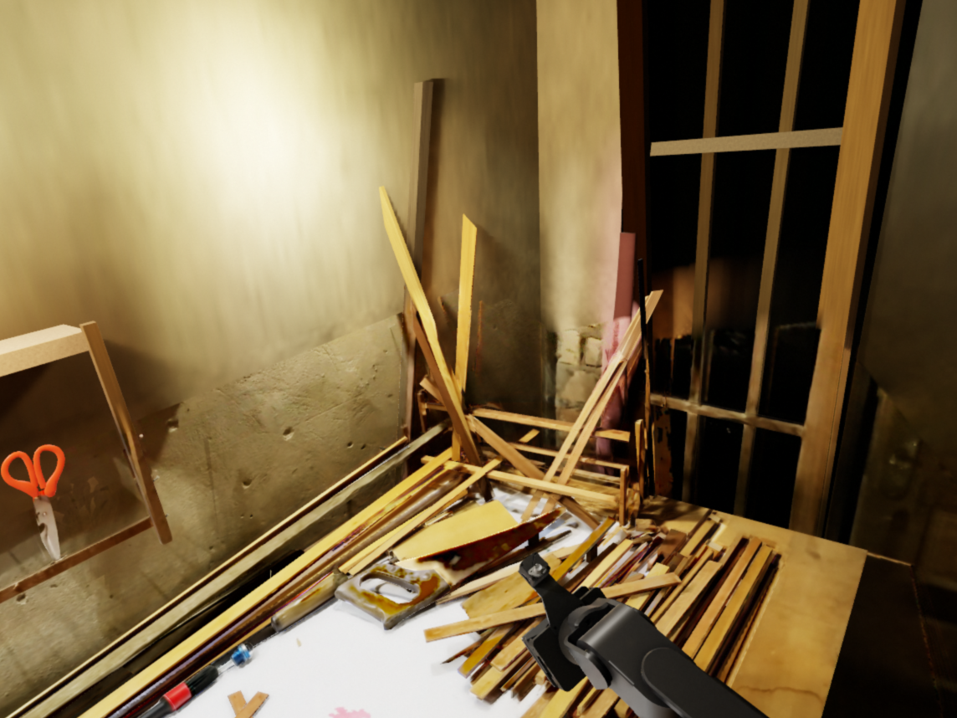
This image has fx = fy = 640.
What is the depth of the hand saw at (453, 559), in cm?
119.1
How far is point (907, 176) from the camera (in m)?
1.154
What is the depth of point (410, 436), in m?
1.427
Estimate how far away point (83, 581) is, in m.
0.925
